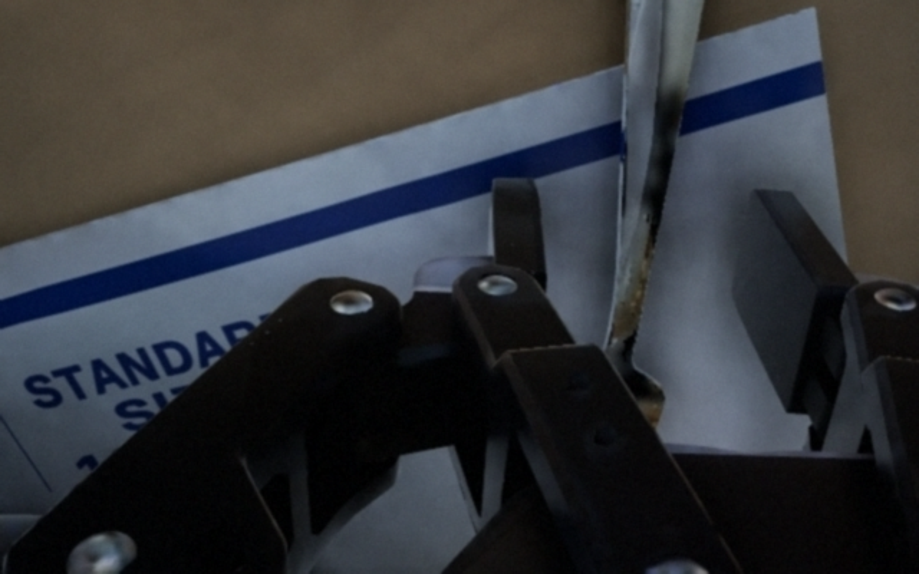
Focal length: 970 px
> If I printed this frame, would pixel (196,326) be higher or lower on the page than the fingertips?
Lower.
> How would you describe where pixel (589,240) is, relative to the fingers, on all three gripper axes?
0.7 cm to the left / 0.6 cm down / 0.8 cm forward.
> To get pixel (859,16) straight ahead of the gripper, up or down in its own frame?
Up.
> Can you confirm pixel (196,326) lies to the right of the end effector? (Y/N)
N.
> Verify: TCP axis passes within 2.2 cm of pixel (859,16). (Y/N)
N.
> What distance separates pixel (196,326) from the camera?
19.1 cm.
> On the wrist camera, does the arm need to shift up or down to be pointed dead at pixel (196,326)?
Down.
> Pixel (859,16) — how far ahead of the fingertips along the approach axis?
1.1 cm.
